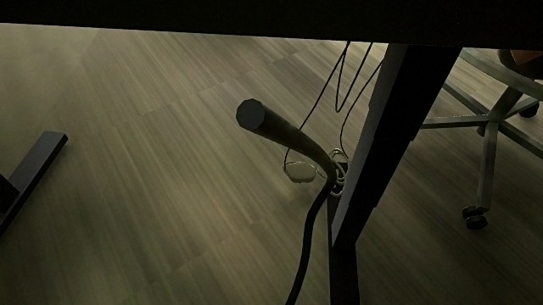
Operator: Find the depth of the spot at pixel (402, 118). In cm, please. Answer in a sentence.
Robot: The depth is 51.9 centimetres.
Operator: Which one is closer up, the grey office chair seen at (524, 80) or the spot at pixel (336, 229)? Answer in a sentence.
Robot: The grey office chair seen at (524, 80) is closest.
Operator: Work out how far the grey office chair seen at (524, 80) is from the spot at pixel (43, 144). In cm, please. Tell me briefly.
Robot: About 134.8 centimetres, straight-line.
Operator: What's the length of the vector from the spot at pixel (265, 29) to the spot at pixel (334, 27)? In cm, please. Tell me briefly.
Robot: About 2.8 centimetres, straight-line.
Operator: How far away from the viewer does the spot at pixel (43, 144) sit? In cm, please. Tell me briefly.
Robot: Close to 112.1 centimetres.
